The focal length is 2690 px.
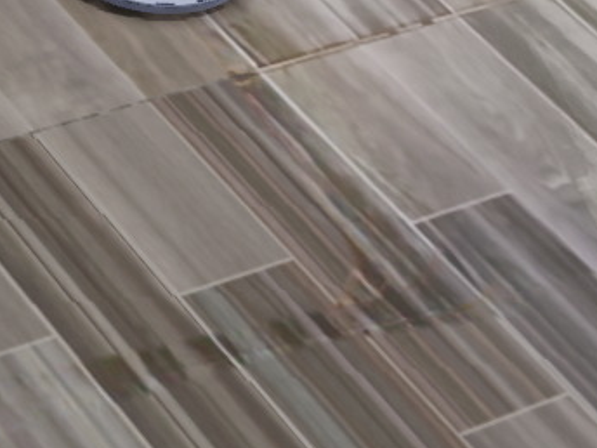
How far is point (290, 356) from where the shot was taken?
48.83 inches

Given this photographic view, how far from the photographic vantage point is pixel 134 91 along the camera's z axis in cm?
137.6

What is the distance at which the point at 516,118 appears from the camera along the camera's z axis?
4.633 ft

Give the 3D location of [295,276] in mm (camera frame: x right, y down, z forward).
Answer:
(-1, 25, 1284)

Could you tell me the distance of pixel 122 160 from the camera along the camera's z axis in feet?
4.37

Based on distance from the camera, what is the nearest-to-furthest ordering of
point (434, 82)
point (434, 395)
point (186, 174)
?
point (434, 395), point (186, 174), point (434, 82)

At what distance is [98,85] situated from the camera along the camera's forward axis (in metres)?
1.37

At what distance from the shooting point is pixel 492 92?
56.16 inches

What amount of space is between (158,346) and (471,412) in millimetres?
146

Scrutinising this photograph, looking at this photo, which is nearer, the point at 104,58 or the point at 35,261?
the point at 35,261

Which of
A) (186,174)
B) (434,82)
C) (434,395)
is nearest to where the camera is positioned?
(434,395)

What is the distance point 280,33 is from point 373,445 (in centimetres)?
30.9

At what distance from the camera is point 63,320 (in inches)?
48.56

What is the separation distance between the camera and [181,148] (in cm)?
134.6

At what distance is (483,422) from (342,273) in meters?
0.11

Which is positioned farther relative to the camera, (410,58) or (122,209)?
(410,58)

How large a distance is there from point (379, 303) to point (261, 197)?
8.9 centimetres

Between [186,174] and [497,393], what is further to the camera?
[186,174]

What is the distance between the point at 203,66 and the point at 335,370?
231 millimetres

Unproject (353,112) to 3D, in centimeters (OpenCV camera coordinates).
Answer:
(2.8, -5.8, 139.3)

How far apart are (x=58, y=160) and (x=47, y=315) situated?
11.4 centimetres

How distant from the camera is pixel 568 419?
1239 mm

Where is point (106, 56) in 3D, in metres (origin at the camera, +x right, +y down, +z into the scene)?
(-0.100, -0.087, 1.394)
